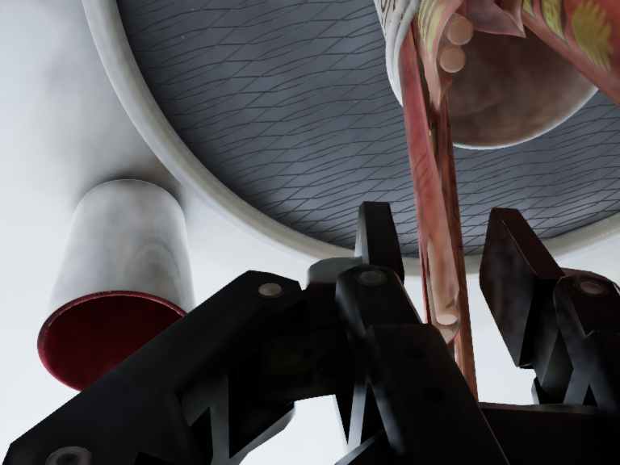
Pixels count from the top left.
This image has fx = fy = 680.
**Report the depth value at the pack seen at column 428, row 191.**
7.1 inches

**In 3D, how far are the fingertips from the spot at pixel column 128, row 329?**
12.0 inches

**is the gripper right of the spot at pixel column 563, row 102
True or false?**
false

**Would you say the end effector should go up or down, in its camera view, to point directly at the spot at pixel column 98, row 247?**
down

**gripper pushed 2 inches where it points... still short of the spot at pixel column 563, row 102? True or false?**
true

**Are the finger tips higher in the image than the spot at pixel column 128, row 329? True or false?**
true

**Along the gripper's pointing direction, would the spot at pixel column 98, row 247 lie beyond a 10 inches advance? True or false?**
false

